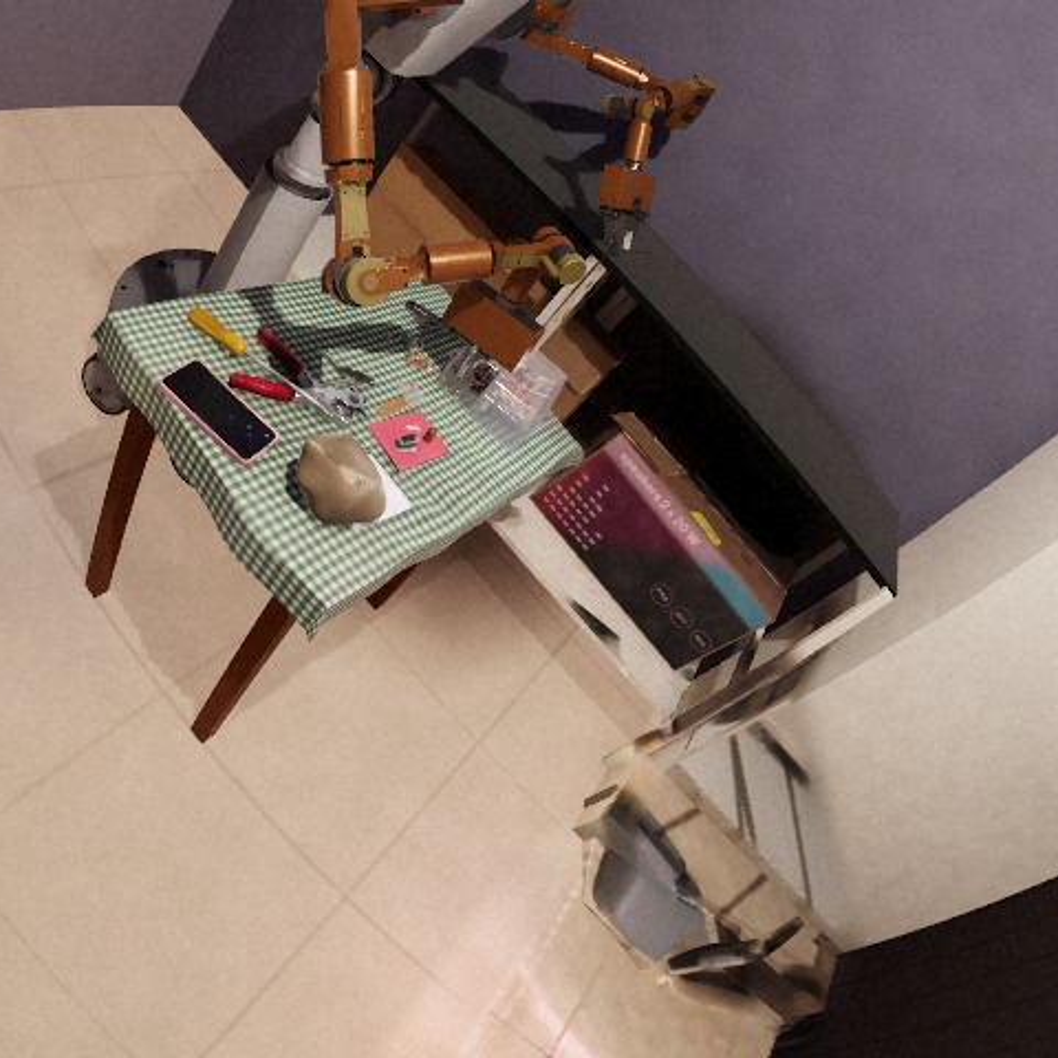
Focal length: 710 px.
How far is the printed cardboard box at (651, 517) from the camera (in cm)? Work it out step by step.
True span ≈ 61.4 cm
Opposite edges: (595, 450), (749, 634)
Apparent span = √((749 − 595)² + (634 − 450)²) = 240 px
Distance = focal length × true span / apparent span = 710 × 61.4 / 240 = 181.6 cm
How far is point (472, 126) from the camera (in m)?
1.411
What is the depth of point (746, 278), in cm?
181.9
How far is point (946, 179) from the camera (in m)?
1.505
